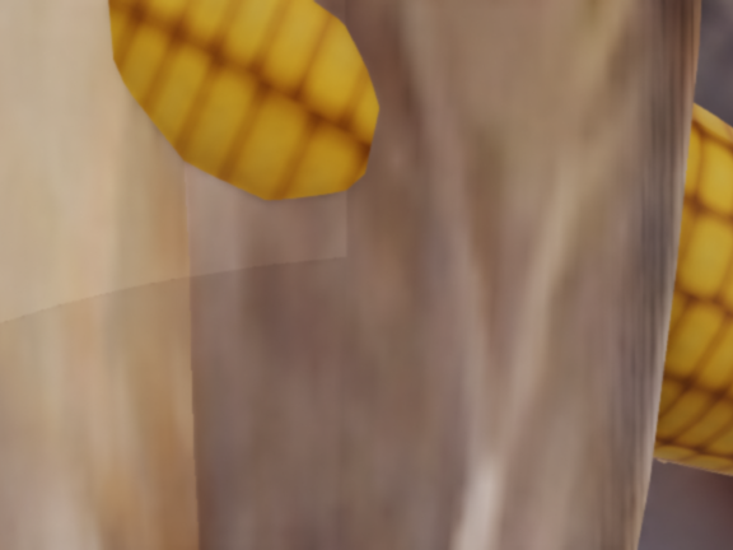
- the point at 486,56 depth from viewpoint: 0.098 m
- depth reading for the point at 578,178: 0.094 m
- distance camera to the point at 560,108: 0.095 m
